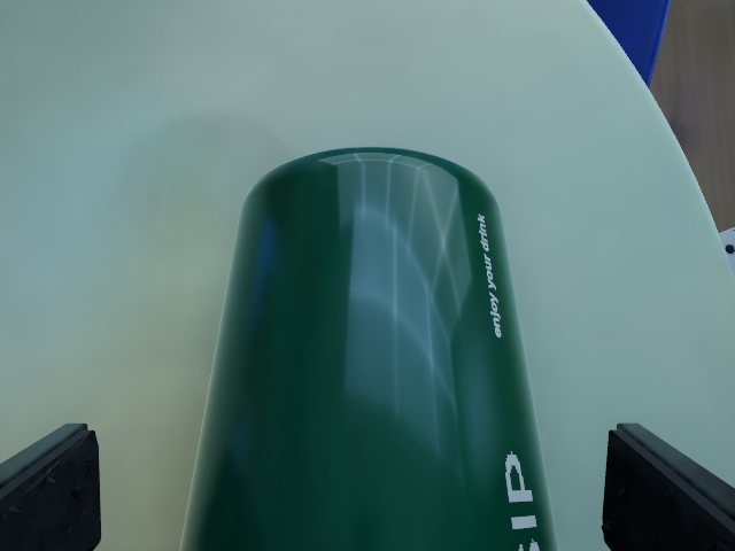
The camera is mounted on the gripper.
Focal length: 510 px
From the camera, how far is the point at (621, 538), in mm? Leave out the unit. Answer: 89
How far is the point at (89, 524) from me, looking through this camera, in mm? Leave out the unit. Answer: 91
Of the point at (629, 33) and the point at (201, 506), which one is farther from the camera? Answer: point at (629, 33)
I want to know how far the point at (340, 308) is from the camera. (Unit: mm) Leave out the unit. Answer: 89
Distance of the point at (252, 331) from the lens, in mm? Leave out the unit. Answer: 95
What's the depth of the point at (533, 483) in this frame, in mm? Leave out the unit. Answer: 89
